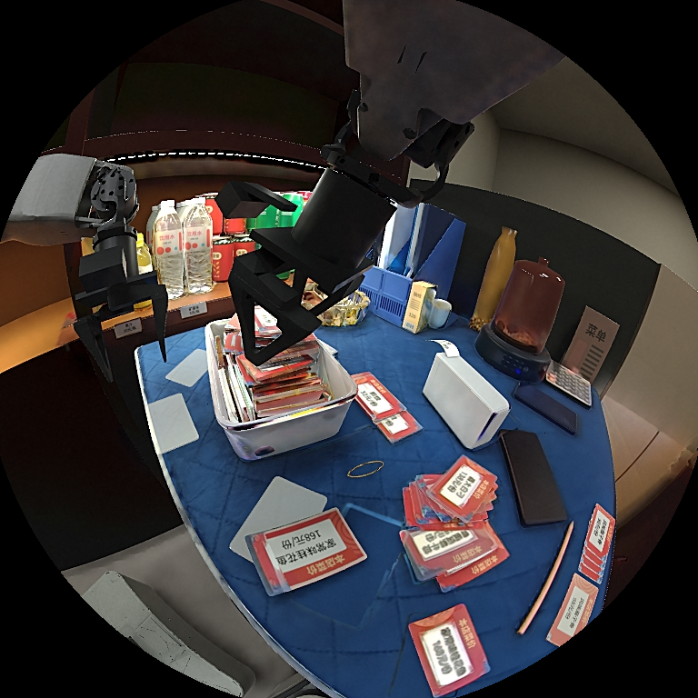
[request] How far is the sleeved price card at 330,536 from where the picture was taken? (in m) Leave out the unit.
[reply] 0.181
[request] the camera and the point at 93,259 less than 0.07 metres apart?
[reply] no
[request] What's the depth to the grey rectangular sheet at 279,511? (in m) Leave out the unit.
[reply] 0.197
